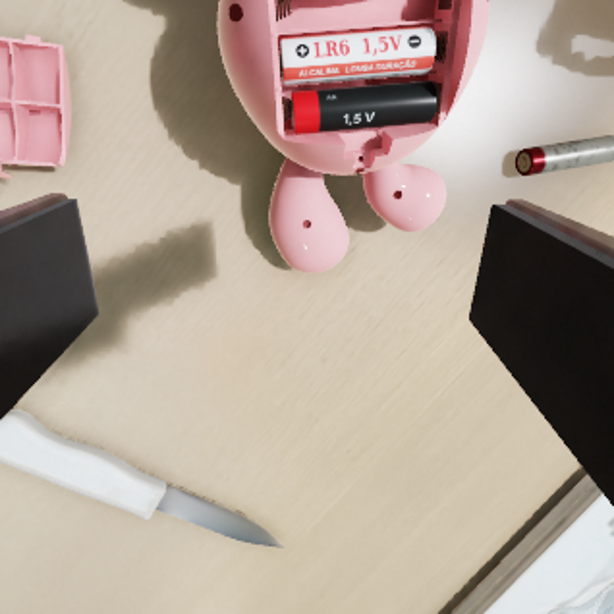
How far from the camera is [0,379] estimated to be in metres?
0.065

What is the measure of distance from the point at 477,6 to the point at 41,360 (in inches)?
5.70

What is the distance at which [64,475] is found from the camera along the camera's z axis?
0.221 meters

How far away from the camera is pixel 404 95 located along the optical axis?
0.132m

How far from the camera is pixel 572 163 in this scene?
0.680ft

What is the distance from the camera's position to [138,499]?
0.235 metres

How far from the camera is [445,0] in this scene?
0.121 m

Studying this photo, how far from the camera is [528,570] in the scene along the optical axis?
1.004ft

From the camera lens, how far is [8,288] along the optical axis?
0.065 m

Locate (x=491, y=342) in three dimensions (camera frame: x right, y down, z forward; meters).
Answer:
(0.038, 0.006, 0.089)

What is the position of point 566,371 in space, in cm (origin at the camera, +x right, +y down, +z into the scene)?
(3.9, 0.8, 6.5)

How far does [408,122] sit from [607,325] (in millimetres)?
108
